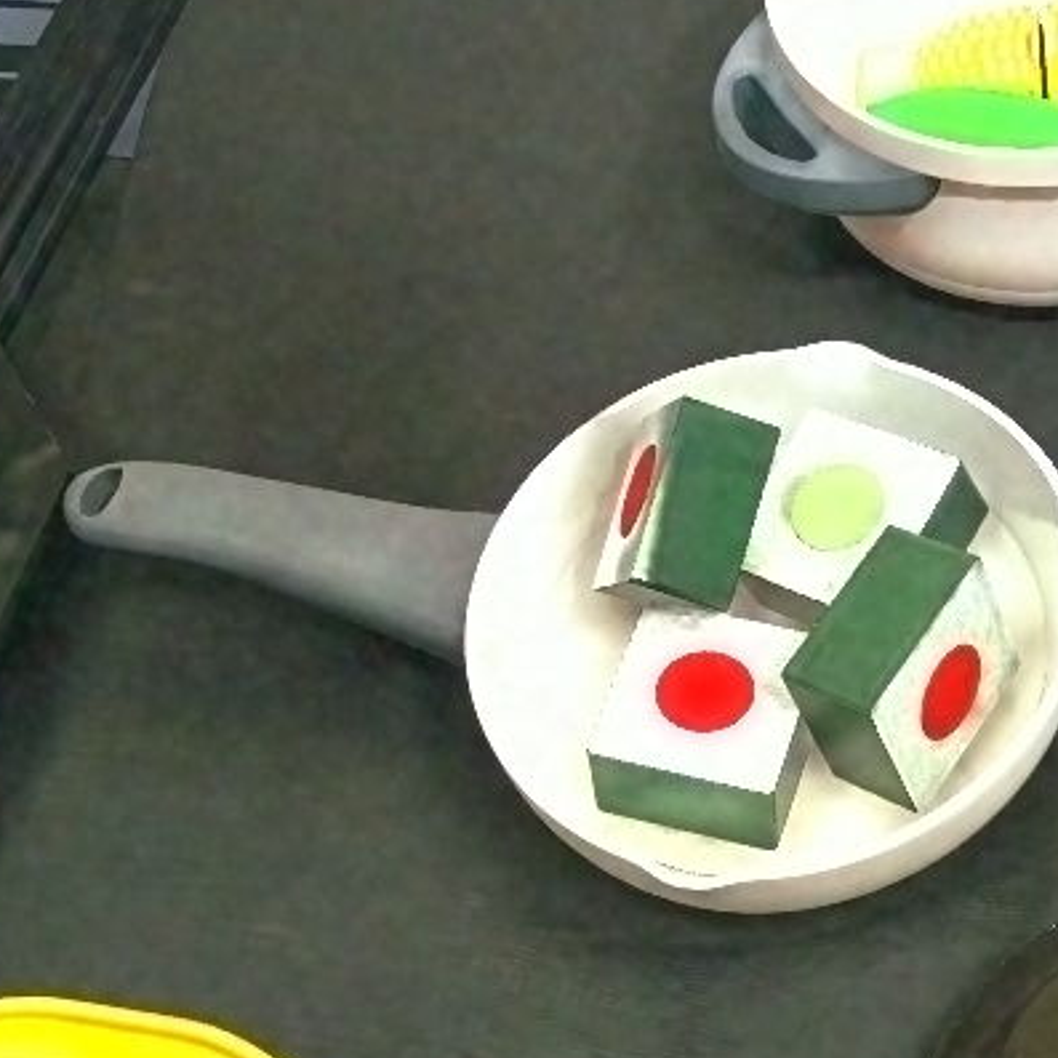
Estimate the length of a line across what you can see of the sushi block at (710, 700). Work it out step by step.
True span ≈ 4.1 cm
Edges: (679, 830), (730, 617)
Span in the image = sqrt((730 - 679)^2 + (830 - 617)^2) = 219 px
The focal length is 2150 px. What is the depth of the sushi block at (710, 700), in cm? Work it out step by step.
Depth = focal length * true span / span in the image = 2150 * 4.1 / 219 = 40.3 cm
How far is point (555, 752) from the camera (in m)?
0.412
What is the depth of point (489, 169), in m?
0.514
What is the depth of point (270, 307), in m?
0.500
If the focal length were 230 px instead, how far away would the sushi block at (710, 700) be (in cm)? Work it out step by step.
Depth = focal length * true span / span in the image = 230 * 4.1 / 219 = 4.3 cm
